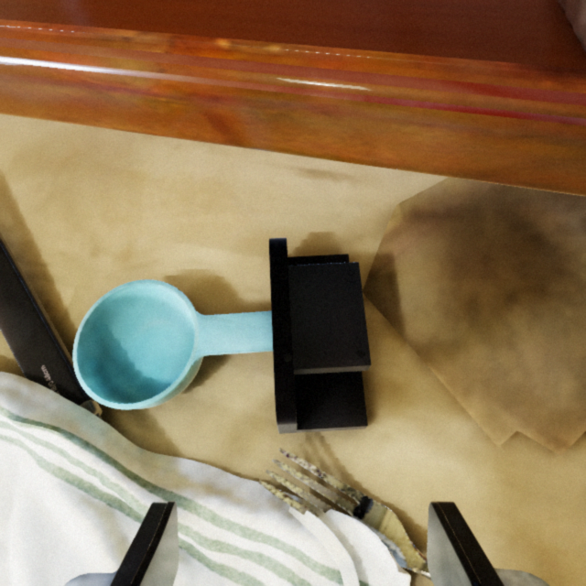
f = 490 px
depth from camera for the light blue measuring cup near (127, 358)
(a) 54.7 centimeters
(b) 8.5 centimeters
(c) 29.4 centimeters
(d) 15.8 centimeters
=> c
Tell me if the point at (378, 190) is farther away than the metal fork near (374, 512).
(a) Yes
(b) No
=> a
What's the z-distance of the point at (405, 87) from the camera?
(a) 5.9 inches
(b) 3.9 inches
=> a
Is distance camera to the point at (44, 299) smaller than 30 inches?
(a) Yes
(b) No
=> a
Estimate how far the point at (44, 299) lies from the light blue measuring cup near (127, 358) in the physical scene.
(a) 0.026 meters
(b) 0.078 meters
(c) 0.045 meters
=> b
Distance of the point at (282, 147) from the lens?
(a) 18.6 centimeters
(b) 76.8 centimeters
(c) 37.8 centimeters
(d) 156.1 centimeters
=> a
